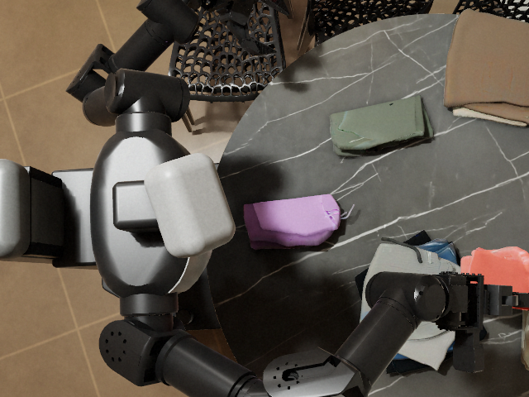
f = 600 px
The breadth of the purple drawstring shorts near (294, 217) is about 0.13 metres.
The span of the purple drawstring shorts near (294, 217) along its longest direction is 0.27 metres.
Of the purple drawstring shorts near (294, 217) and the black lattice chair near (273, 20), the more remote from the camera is the black lattice chair.
